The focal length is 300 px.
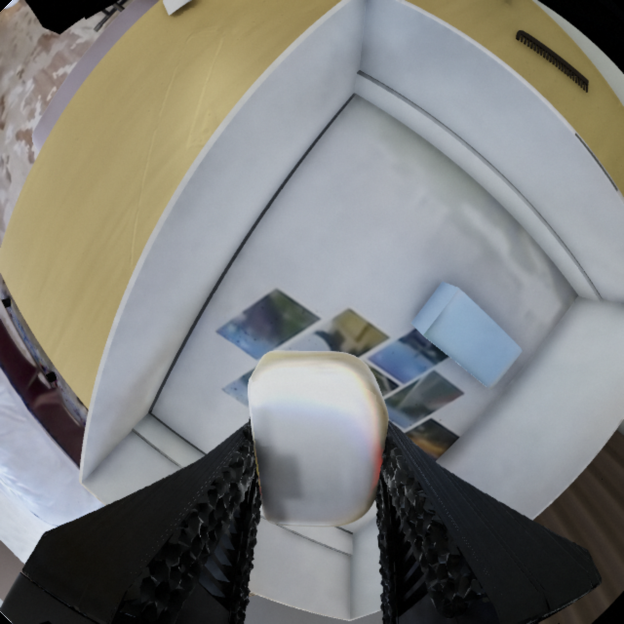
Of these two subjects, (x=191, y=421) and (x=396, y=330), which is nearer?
(x=396, y=330)

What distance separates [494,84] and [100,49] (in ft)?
3.48

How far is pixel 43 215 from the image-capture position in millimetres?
245

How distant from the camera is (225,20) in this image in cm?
18.5

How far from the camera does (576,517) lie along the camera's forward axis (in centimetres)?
59.2

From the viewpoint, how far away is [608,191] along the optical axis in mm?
70

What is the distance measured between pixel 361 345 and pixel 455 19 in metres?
0.33

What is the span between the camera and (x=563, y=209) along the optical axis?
0.354 feet

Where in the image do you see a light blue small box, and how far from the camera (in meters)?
(455, 317), 0.152 meters

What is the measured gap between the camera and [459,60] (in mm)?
75

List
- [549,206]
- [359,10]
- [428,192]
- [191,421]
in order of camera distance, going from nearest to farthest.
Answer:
[359,10]
[549,206]
[428,192]
[191,421]

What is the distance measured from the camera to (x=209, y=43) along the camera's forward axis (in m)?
0.19

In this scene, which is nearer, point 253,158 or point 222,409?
point 253,158

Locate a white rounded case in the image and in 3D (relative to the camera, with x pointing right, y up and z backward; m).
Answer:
(319, 475), at (0.002, -0.046, -0.075)

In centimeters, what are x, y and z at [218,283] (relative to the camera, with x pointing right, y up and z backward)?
(-6.0, 1.9, -18.6)

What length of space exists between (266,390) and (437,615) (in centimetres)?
6.2

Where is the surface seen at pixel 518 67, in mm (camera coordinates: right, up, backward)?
(200, 237, -170)

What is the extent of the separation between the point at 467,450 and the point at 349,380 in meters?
0.18

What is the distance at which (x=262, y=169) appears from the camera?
126 millimetres
